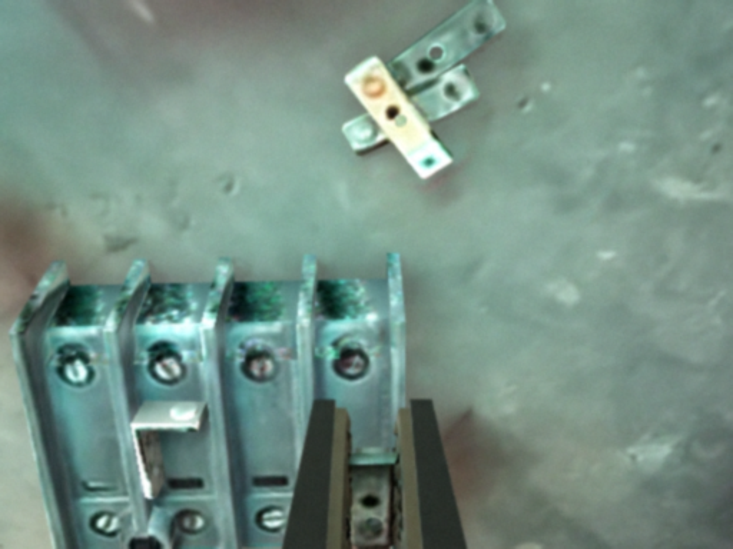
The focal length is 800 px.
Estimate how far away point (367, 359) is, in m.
0.180
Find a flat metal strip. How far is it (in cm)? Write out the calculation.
Position in the image: (460, 80)
Edges: (416, 107), (472, 79)
Size in the image = √((472 − 416)² + (107 − 79)²) = 63 px
Real size ≈ 1.3 cm
Distance = focal length × real size ÷ size in the image = 800 × 1.3 ÷ 63 = 16.5 cm
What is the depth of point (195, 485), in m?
0.195
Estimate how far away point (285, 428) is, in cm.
18.8
